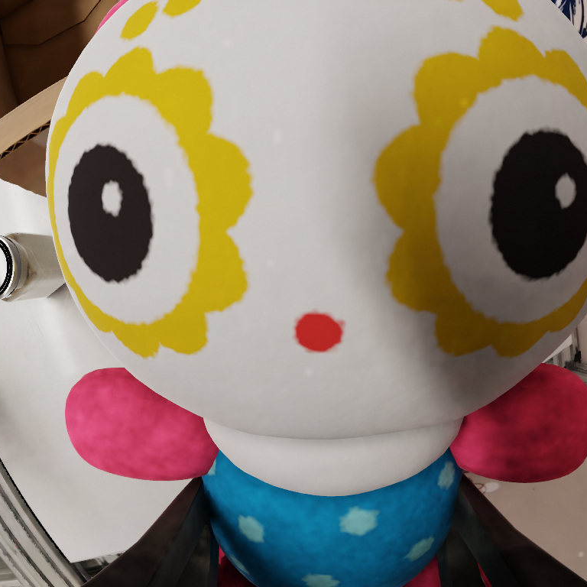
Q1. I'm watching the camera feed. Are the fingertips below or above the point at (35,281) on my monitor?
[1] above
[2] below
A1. 2

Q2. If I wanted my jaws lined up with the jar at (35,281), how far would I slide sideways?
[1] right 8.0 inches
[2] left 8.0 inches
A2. 2

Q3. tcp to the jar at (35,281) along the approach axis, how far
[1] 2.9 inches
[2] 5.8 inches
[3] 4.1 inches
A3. 2

